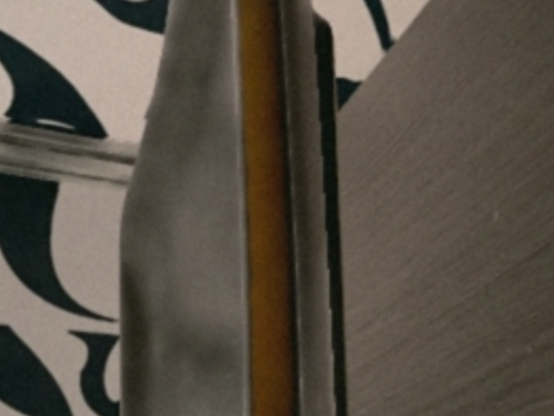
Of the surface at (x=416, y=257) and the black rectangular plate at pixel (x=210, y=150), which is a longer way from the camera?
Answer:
I'd go with the surface at (x=416, y=257).
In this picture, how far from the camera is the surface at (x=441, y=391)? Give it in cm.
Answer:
42.9 cm.
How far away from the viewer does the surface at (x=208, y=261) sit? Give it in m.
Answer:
Somewhere near 0.183 m.
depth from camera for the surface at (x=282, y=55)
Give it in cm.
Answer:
8.5 cm.
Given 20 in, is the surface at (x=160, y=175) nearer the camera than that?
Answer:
yes
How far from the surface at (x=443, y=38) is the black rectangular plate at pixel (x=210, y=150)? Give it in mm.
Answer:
~340 mm
